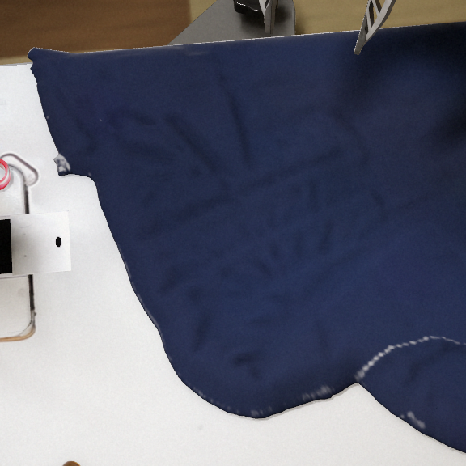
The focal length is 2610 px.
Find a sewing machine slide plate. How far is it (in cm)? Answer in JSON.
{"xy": [41, 252], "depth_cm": 238.0}
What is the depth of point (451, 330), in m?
2.333
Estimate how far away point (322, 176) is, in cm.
240.7
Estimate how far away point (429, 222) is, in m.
2.389
